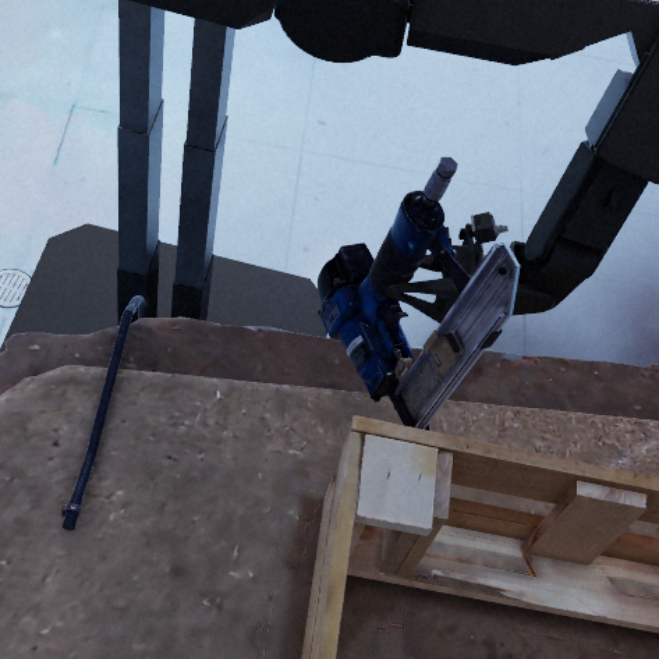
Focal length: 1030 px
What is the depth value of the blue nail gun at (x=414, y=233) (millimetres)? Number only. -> 1133
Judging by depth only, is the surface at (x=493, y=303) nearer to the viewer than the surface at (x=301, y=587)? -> yes
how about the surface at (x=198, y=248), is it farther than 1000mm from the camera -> yes
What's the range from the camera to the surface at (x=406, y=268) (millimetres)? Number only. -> 1183
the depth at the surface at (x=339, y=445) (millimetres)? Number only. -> 1328
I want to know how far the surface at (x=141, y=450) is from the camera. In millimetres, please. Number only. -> 1280
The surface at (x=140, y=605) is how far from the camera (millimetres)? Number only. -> 1176
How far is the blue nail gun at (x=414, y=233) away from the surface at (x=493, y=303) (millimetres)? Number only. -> 133
